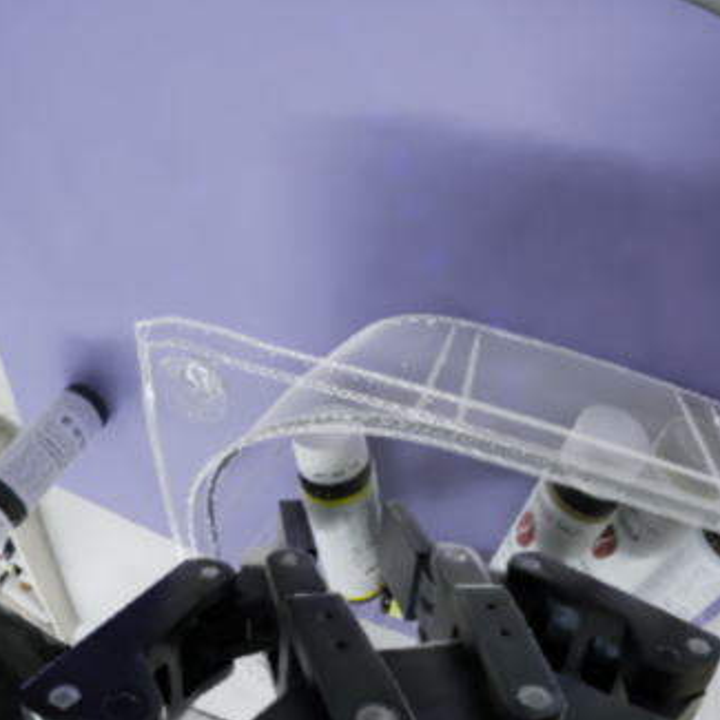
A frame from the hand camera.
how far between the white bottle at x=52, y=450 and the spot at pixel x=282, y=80 15.1 centimeters
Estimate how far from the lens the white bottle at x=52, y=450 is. 18.0 centimeters
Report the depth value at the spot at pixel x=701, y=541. 13.2 centimeters
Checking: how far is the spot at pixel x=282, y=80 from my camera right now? 11.8 centimeters
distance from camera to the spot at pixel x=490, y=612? 9.6 centimeters
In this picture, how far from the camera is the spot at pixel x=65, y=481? 26.2 centimeters
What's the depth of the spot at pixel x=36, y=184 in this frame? 15.3 centimeters
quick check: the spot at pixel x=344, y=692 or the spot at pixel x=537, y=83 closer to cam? the spot at pixel x=344, y=692
